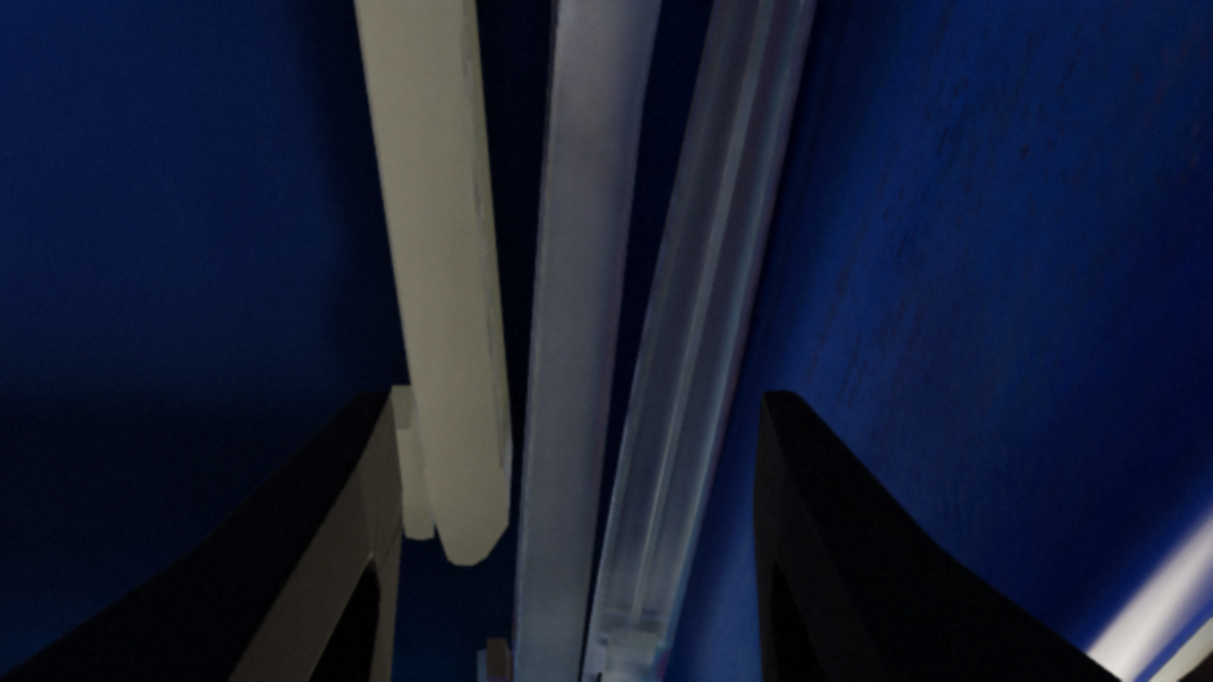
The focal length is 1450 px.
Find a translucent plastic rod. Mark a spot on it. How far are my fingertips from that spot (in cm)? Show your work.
Where the fingertips would meet: pixel (577, 443), depth ~ 13.0 cm
Translucent plastic rod: pixel (728, 191), depth ~ 19.2 cm
Forward = object depth - fingertip depth = 19.2 - 13.0 = 6.2 cm
Right of the fingertips ~ 1.9 cm
Down from the fingertips ~ -2.9 cm
Total distance = sqrt(forward**2 + right**2 + down**2) = sqrt(6.2**2 + 1.9**2 + (-2.9)**2) = 7.1 cm
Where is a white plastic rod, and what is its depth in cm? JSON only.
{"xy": [435, 149], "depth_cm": 18.3}
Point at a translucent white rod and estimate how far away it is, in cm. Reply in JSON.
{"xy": [588, 89], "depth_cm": 17.6}
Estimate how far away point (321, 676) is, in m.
0.12
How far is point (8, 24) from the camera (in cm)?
18.9
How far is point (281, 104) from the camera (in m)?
0.20
